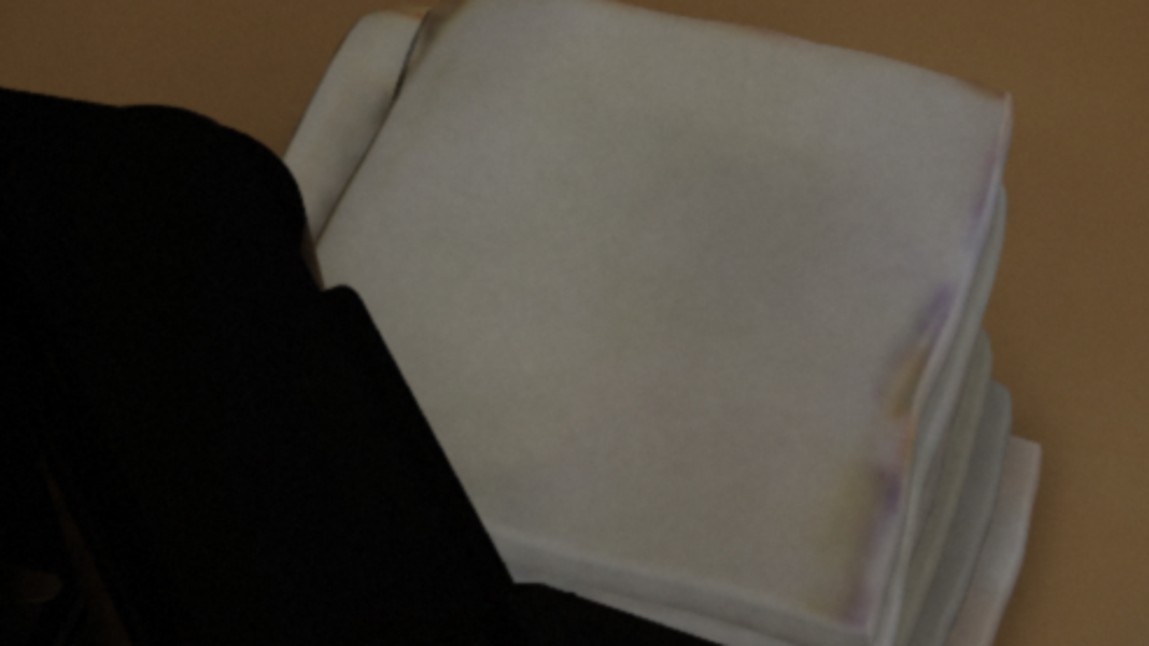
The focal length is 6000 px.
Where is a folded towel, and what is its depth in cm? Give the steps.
Location: (737, 197)
Endpoints: (331, 208), (938, 378)
Span in pixels = √((938 − 331)² + (378 − 208)²) = 630 px
Real span ≈ 14.5 cm
Depth = focal length × real span / span in pixels = 6000 × 14.5 / 630 = 138.1 cm
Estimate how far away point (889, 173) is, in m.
1.358
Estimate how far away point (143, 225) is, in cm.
96.4
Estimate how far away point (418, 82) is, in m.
1.378
